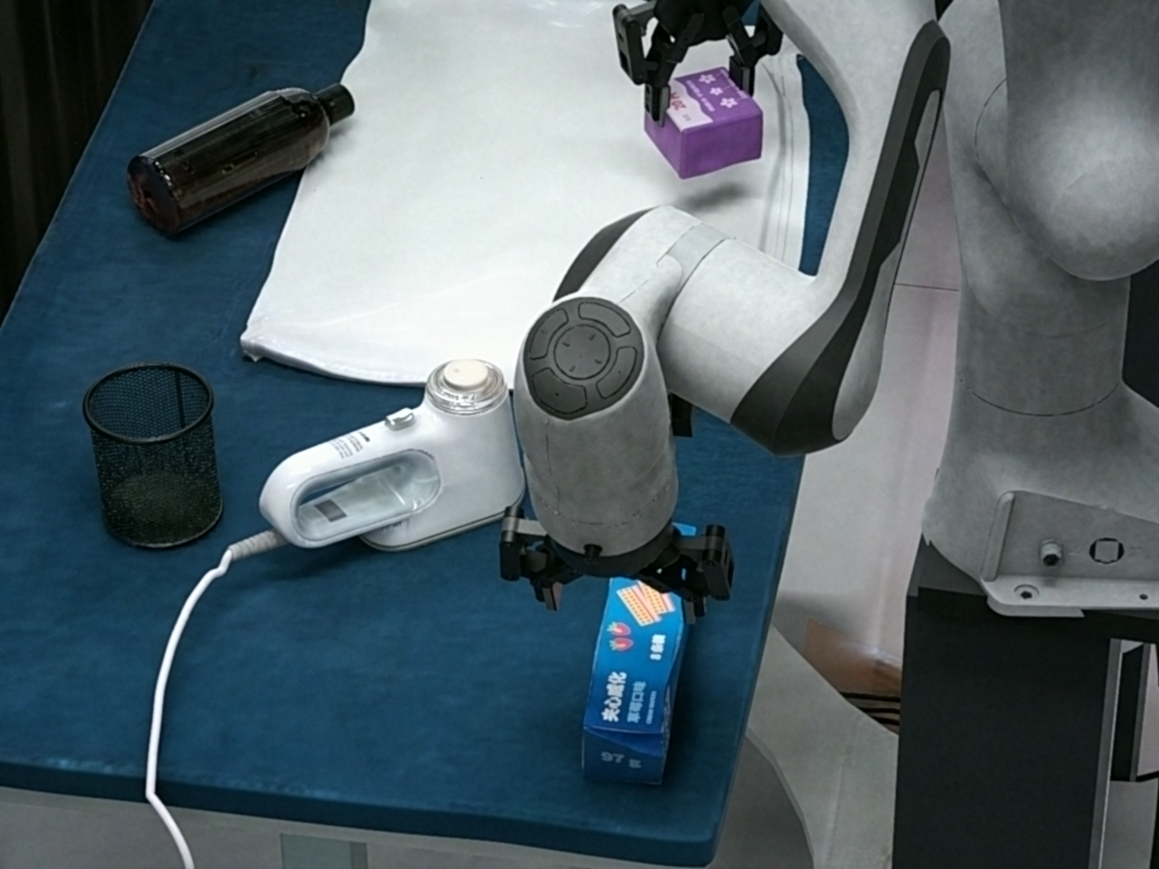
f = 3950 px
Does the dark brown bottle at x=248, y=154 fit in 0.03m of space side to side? no
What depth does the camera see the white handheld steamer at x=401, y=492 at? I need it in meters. 2.7m
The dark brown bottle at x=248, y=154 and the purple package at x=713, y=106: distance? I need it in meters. 0.4m
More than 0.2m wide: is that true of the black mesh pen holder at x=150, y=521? no
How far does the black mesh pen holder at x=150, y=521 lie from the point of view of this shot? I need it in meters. 2.7m
